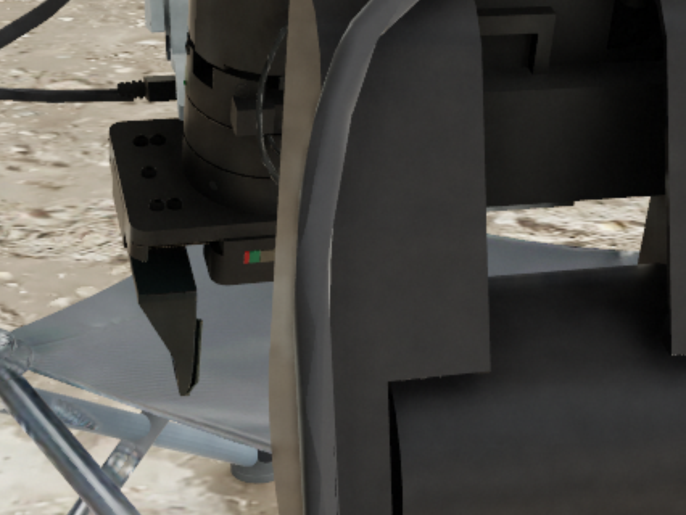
How far does the folding camp stool seen at (x=116, y=366) lie from the point of view of this shot?
Answer:
about 798 millimetres
whether the point at (x=667, y=461) is farther from the viewer than the point at (x=240, y=121)
Write 1 for yes and 0 for no.
Answer:
0
How far is the point at (x=396, y=147) from me, looking through this camera?
Answer:
about 289 millimetres
Tell me how far into the scene the point at (x=450, y=473) sits, measured from the camera.
Answer:
about 301 millimetres
I want to know how far the folding camp stool seen at (x=116, y=366) is from the point at (x=361, y=462).
Answer:
about 514 millimetres
Could you estimate how far the point at (x=361, y=462) is from the camera?
Answer:
about 296 millimetres
From where this photo was taken, how far away is the point at (x=569, y=385)?
Answer:
about 308 millimetres
Depth to the point at (x=606, y=26), please.
Answer:
about 323 millimetres
